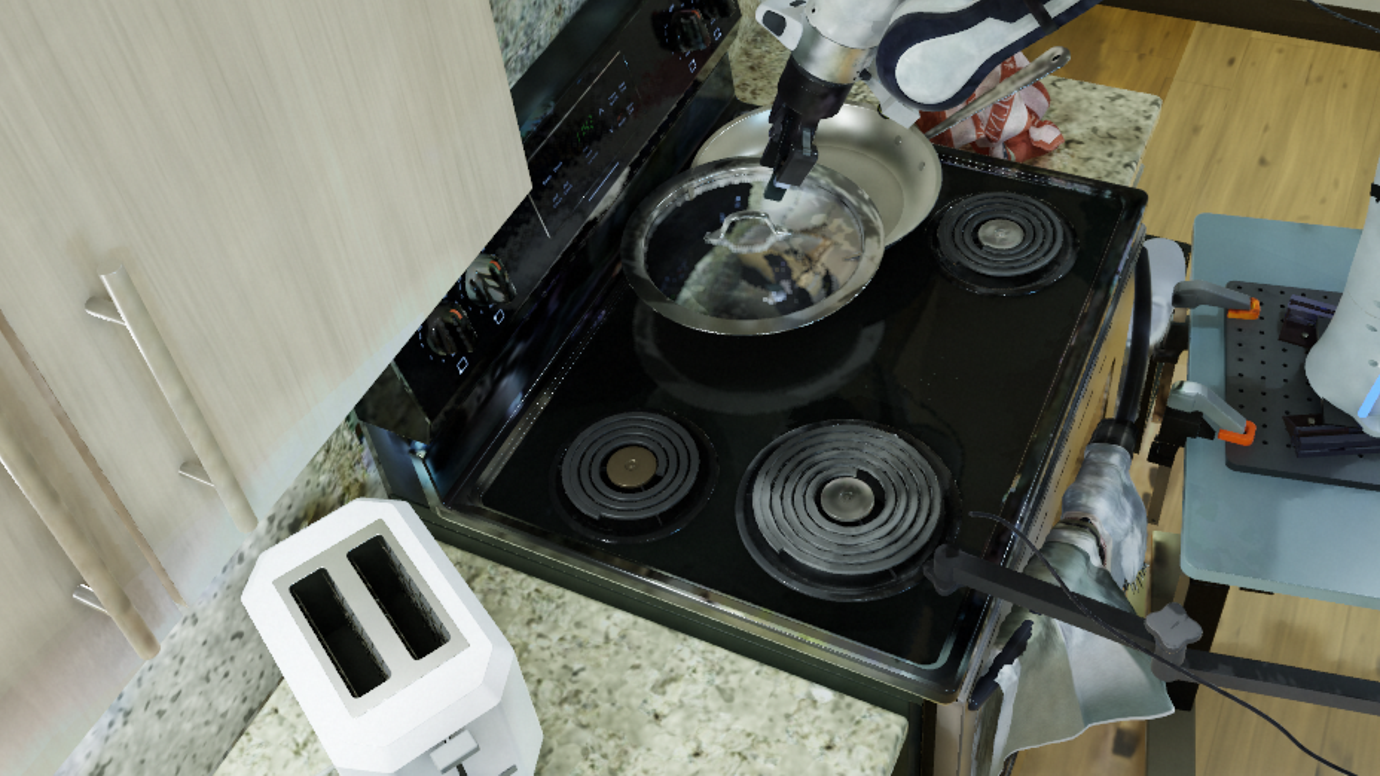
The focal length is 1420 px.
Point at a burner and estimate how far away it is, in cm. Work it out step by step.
Pixel: (1004, 251)
Edges: (938, 234), (1062, 234)
Apparent size = 1062 − 938 = 124 px
True size ≈ 14.9 cm
Depth = focal length × true size / apparent size = 1420 × 14.9 / 124 = 170.6 cm
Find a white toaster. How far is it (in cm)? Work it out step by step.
Pixel: (430, 659)
Edges: (306, 715), (487, 612)
Apparent size = √((487 − 306)² + (715 − 612)²) = 208 px
True size ≈ 17.7 cm
Depth = focal length × true size / apparent size = 1420 × 17.7 / 208 = 120.8 cm
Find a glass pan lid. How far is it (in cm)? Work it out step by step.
Pixel: (677, 263)
Edges: (620, 245), (884, 245)
Apparent size = 884 − 620 = 264 px
True size ≈ 31.4 cm
Depth = focal length × true size / apparent size = 1420 × 31.4 / 264 = 168.9 cm
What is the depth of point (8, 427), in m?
0.630
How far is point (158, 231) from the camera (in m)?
0.735
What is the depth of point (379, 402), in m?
1.428
